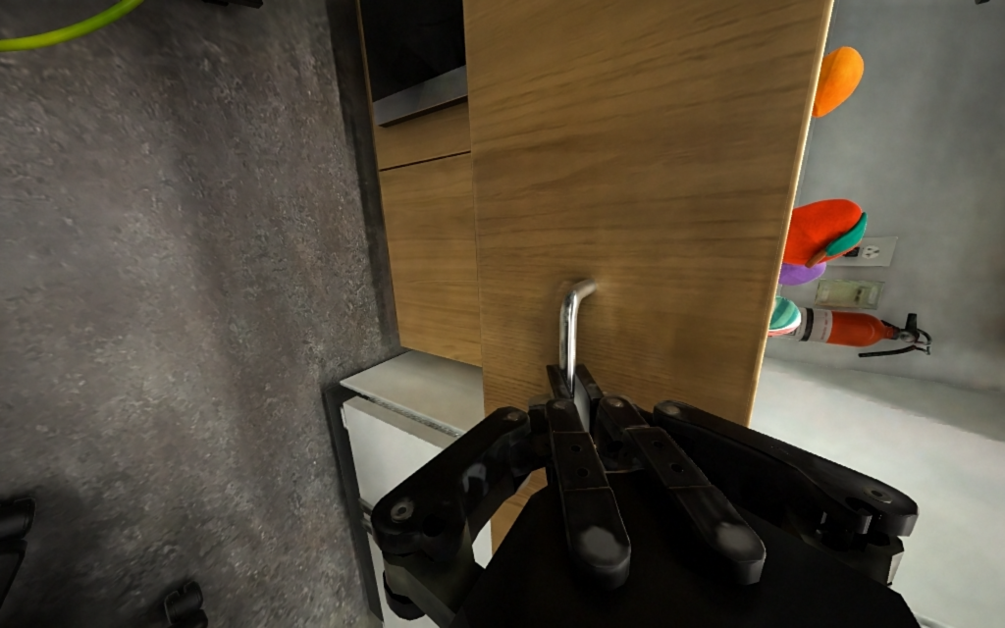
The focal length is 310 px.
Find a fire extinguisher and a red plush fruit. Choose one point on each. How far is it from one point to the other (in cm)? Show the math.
Fire extinguisher: at (849, 328), depth: about 73.4 cm
Red plush fruit: at (824, 239), depth: about 34.8 cm
Offset across the image: about 46.9 cm
Depth offset = 73.4 - 34.8 = 38.6 cm
Straight-line distance = sqrt(offset across the image^2 + depth offset^2) = sqrt(46.9^2 + 38.6^2) = 60.7 cm
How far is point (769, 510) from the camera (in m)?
0.09
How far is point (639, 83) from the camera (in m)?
0.13
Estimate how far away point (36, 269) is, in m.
0.46
